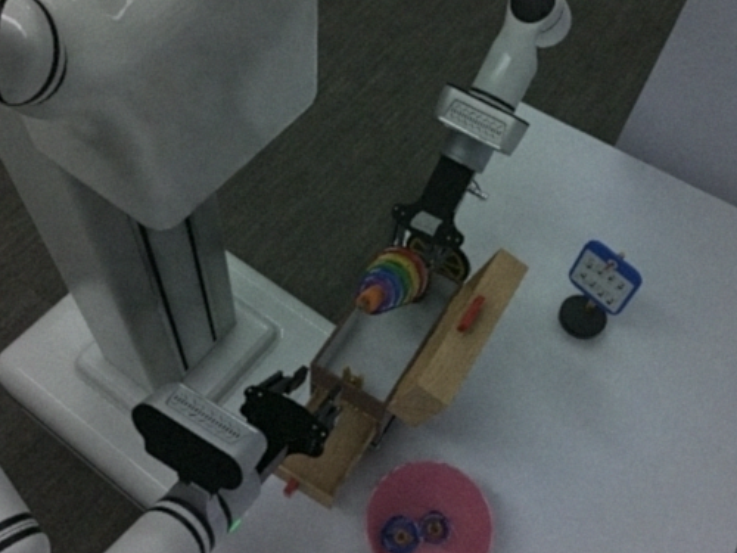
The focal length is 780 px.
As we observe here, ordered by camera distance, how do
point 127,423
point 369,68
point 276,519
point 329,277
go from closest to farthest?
point 276,519 < point 127,423 < point 329,277 < point 369,68

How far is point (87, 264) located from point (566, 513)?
721 mm

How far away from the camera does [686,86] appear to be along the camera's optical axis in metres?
1.20

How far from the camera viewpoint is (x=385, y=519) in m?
0.94

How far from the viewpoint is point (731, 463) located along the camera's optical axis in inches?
40.65

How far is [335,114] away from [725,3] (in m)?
1.39

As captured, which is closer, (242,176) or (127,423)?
(127,423)

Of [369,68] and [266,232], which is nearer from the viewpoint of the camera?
[266,232]

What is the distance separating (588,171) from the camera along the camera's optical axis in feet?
4.23

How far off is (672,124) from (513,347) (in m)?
0.48

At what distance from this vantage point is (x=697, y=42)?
1132mm

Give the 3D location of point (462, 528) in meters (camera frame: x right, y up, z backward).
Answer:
(0.114, -0.307, -0.942)

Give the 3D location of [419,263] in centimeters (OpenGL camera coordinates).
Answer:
(5.7, 1.5, -87.1)

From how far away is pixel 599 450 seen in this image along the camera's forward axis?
1.03 m

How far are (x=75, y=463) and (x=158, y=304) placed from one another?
2.309 feet

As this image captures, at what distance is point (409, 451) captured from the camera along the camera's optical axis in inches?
39.90

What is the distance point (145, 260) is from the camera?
3.640ft
